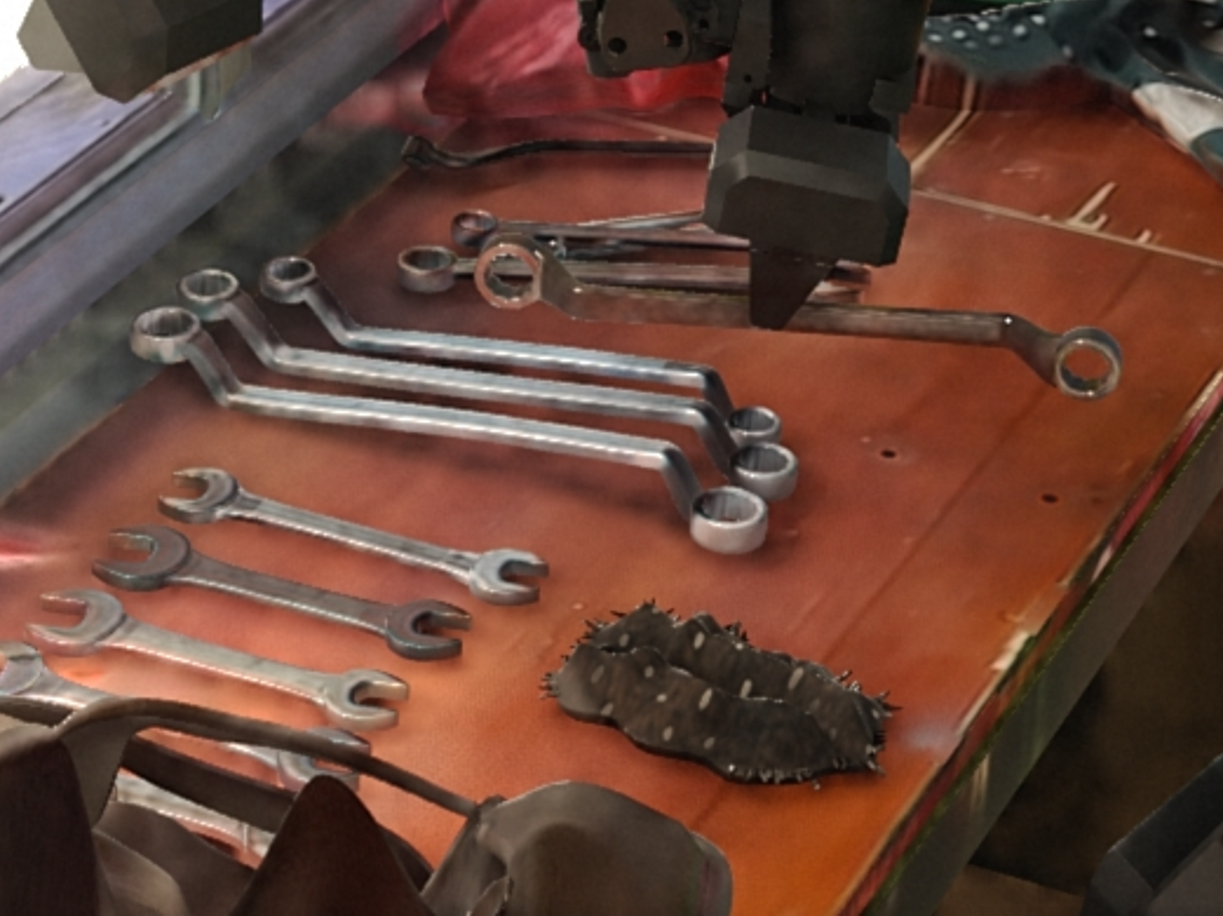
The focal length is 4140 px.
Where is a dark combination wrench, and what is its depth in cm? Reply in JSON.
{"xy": [489, 231], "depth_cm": 154.1}
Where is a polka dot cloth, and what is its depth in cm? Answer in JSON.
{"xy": [1174, 66], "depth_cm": 169.1}
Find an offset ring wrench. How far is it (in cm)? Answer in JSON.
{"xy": [299, 273], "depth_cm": 149.2}
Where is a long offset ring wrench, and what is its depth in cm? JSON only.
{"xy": [691, 412], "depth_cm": 139.5}
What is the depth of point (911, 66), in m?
1.331
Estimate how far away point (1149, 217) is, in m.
1.600
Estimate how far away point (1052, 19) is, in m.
1.678
